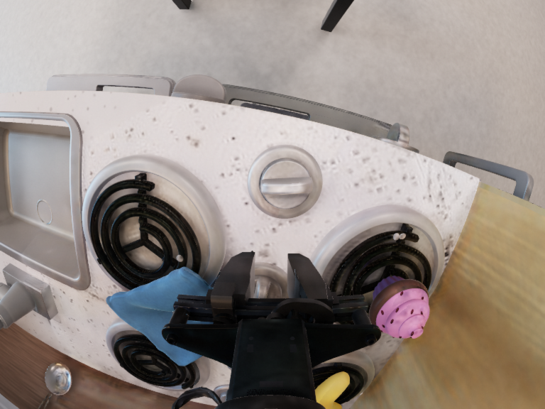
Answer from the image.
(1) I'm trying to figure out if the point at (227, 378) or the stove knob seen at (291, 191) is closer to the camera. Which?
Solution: stove knob seen at (291, 191)
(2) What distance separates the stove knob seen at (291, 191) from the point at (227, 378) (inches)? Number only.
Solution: 10
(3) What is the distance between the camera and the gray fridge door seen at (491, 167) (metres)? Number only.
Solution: 0.22
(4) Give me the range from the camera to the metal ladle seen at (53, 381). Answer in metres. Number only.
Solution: 0.21
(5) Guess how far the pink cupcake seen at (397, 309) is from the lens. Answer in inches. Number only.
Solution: 6
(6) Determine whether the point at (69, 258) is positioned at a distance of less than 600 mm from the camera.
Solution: yes
